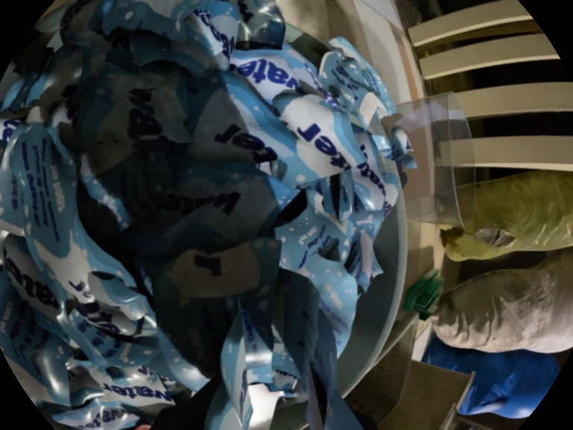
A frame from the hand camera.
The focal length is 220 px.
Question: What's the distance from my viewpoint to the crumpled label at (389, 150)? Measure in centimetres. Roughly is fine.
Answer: It's 16 centimeters away.

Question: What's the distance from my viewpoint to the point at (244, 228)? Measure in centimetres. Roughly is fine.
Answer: It's 8 centimeters away.

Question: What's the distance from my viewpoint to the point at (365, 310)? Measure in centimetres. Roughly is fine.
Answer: It's 23 centimeters away.

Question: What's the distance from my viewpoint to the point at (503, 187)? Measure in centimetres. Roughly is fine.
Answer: It's 47 centimeters away.

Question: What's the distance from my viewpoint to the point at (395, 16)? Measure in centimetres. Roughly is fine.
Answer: It's 52 centimeters away.

